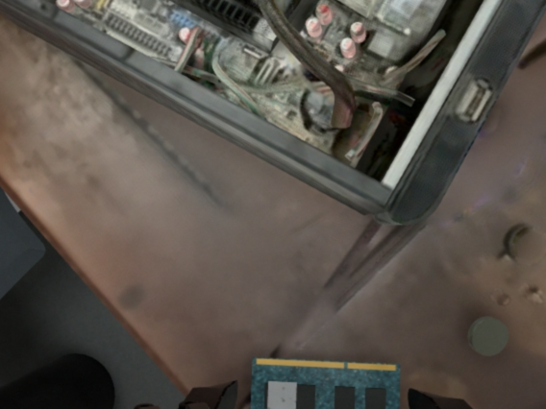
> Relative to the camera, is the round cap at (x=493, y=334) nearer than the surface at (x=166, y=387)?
yes
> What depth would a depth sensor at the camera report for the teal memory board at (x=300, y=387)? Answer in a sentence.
Along the camera's viewing axis, the teal memory board at (x=300, y=387) is 22.5 centimeters out.
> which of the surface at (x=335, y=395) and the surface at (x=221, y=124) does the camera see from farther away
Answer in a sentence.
Of the surface at (x=335, y=395) and the surface at (x=221, y=124), the more remote from the camera is the surface at (x=335, y=395).
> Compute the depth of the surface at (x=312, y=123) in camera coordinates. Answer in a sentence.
Relative to the camera, the surface at (x=312, y=123) sits at a depth of 22.1 centimeters.
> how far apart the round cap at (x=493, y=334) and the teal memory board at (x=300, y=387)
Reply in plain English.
Straight-line distance, the round cap at (x=493, y=334) to the teal memory board at (x=300, y=387): 9.0 centimeters.
